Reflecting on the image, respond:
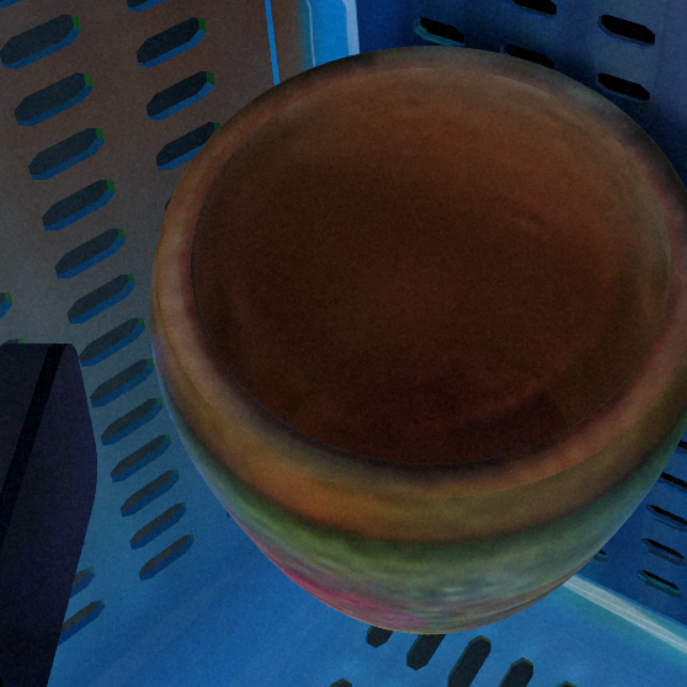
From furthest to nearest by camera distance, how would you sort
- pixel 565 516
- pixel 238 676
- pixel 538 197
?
pixel 238 676 > pixel 538 197 > pixel 565 516

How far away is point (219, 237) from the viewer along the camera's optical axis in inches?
6.41

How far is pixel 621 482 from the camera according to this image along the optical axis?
13.8 cm

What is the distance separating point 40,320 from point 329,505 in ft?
0.183

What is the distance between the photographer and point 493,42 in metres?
0.165

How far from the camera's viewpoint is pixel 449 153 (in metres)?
0.173

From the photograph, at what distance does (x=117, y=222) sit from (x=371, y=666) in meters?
0.090

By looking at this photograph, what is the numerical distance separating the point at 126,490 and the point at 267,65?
6.3cm

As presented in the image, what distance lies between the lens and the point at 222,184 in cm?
15.4

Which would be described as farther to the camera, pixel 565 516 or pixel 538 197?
pixel 538 197

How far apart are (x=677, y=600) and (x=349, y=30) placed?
0.320ft

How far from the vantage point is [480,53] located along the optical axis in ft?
0.519

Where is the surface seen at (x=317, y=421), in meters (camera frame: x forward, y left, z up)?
(0.191, 0.003, -0.010)

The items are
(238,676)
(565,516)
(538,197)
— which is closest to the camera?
(565,516)

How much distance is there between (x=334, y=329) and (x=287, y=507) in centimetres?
5.6

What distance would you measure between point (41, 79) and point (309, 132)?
3.0 centimetres

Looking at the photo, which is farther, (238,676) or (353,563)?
(238,676)

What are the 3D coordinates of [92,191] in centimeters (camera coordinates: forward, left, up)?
(24.9, 4.3, 2.6)

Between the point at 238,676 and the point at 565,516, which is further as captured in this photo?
the point at 238,676

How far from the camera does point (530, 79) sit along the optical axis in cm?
15.6

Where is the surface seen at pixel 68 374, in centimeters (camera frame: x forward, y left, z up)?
(15.0, 2.8, -0.3)

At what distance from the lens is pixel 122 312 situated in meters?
0.183

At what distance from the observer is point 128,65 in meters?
0.164
